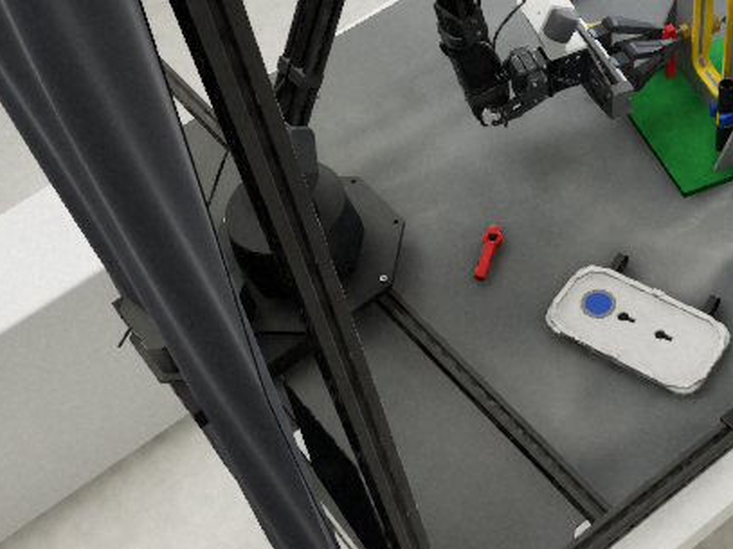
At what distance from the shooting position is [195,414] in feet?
3.50

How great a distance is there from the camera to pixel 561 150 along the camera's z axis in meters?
1.23

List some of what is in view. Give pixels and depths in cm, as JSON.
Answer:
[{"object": "black tube", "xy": [726, 92], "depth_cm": 110.7}, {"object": "rounded white panel", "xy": [697, 353], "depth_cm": 102.3}]

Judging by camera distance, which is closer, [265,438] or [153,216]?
[153,216]

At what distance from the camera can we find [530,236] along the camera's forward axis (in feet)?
3.81

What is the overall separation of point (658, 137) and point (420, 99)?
289 millimetres

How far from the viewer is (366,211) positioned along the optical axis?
1169mm

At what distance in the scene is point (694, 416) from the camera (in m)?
0.99

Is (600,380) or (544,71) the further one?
(544,71)

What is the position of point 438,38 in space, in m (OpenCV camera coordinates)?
(0.091, -0.297, 1.388)

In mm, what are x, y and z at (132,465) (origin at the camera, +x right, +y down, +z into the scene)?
(-416, 339, 1970)

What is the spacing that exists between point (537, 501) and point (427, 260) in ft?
1.00

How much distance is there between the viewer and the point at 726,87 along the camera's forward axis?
1.12 meters

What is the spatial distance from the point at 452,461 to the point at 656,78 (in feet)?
1.74

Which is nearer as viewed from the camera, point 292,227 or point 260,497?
point 292,227

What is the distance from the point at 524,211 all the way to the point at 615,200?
9.6cm

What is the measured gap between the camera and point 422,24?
1.41 m

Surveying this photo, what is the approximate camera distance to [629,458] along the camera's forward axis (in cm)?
98.2
